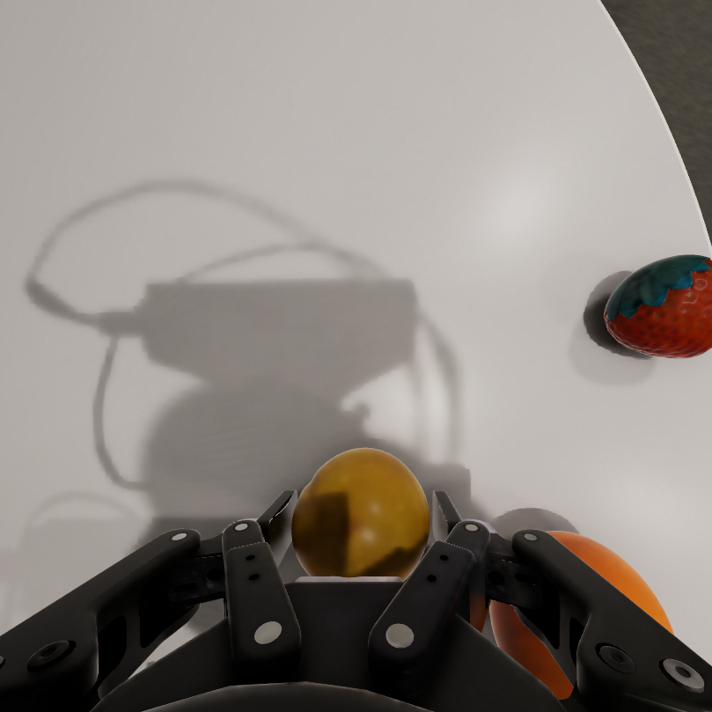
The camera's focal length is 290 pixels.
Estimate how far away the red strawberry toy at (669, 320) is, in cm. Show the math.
Real span ≈ 4.6 cm
Edge pixels: (669, 257), (669, 357)
Span in pixels = 357 - 257 = 100 px
Distance from the camera = focal length * real span / span in pixels = 290 * 4.6 / 100 = 13.3 cm
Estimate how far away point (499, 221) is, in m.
0.16
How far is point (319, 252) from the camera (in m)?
0.16
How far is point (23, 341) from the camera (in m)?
0.16
